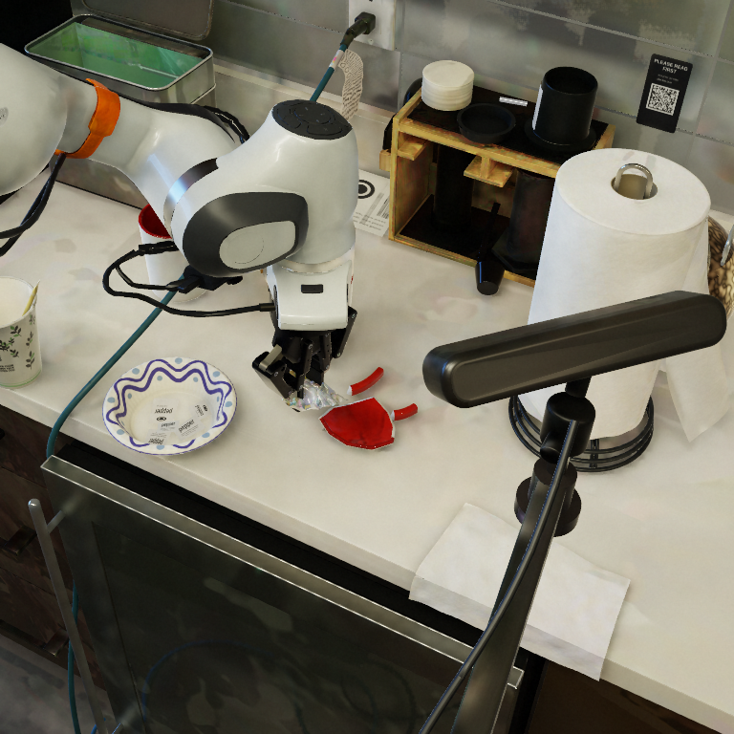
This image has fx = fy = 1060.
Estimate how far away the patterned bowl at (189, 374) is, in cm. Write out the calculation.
Actual size ≈ 14.9 cm
Edges: (104, 421), (234, 391)
Size in the image = √((234 - 104)² + (421 - 391)²) = 133 px
Distance from the camera = focal length · actual size / size in the image = 1060 · 14.9 / 133 = 118.8 cm
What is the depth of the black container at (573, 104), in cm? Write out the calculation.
Actual size ≈ 10.6 cm
Edges: (559, 153), (562, 67)
Size in the image = √((562 - 559)² + (153 - 67)²) = 86 px
Distance from the camera = focal length · actual size / size in the image = 1060 · 10.6 / 86 = 130.7 cm
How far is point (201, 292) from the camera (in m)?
1.374
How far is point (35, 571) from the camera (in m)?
1.609
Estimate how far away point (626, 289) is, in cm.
101.1
